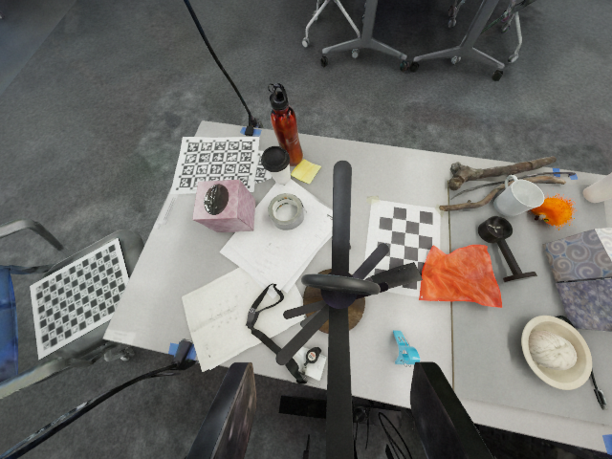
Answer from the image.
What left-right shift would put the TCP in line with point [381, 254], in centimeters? About 5.3 centimeters right.
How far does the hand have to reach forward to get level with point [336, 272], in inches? It's 1.6 inches.
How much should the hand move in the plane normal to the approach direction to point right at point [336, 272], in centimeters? Go 0.2 centimeters right and 2.2 centimeters up.
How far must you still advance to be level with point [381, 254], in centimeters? 14.1 centimeters ahead.
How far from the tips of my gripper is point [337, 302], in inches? Distance is 1.3 inches.
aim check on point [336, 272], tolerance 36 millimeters yes
